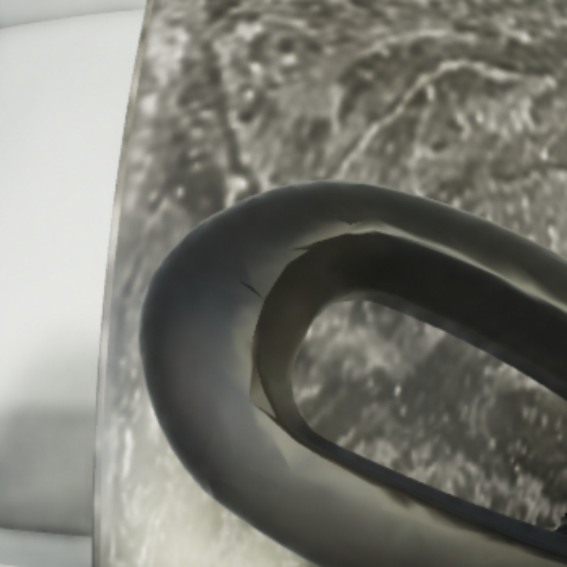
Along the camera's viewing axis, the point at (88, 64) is 39.7 cm out.
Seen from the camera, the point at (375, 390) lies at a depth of 15.2 cm.
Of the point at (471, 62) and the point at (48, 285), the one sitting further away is the point at (48, 285).
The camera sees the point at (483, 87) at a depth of 18.7 cm.
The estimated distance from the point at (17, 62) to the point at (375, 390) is 40.7 cm.
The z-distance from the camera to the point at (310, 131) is 17.7 cm.
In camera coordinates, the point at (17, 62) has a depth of 40.0 cm.
